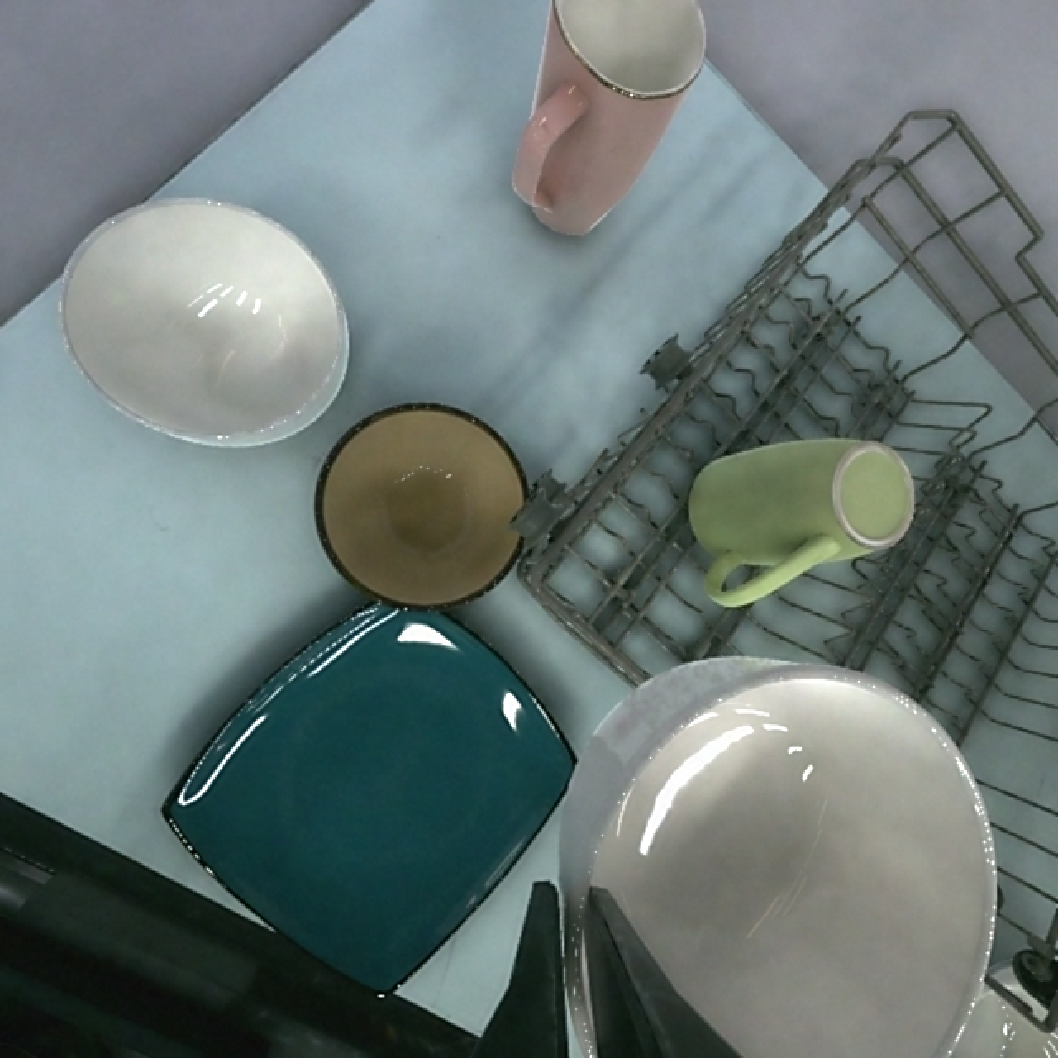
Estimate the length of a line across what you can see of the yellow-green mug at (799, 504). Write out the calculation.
Actual span ≈ 7.6 cm
Opposite edges: (782, 443), (816, 563)
Span in pixels = √((816 − 782)² + (563 − 443)²) = 125 px
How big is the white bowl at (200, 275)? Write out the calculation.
Actual span ≈ 12.0 cm
Opposite edges: (167, 434), (243, 206)
Span in pixels = √((243 − 167)² + (434 − 206)²) = 240 px
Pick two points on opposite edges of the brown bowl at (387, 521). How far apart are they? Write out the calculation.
Actual span ≈ 11.2 cm
Opposite edges: (408, 611), (432, 403)
Span in pixels = √((432 − 408)² + (611 − 403)²) = 209 px
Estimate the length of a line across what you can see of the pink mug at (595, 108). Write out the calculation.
Actual span ≈ 7.7 cm
Opposite edges: (534, 95), (669, 125)
Span in pixels = √((669 − 534)² + (125 − 95)²) = 138 px
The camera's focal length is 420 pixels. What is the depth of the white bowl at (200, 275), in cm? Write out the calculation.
Depth = focal length × actual span / span in pixels = 420 × 12.0 / 240 = 21.0 cm
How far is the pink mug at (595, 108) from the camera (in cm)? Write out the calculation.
Depth = focal length × actual span / span in pixels = 420 × 7.7 / 138 = 23.4 cm
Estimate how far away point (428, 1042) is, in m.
0.278
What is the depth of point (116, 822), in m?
0.232
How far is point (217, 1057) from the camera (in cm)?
22.2
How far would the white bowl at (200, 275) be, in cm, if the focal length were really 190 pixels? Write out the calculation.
Depth = focal length × actual span / span in pixels = 190 × 12.0 / 240 = 9.5 cm
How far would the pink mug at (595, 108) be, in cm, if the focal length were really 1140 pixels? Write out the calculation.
Depth = focal length × actual span / span in pixels = 1140 × 7.7 / 138 = 63.6 cm
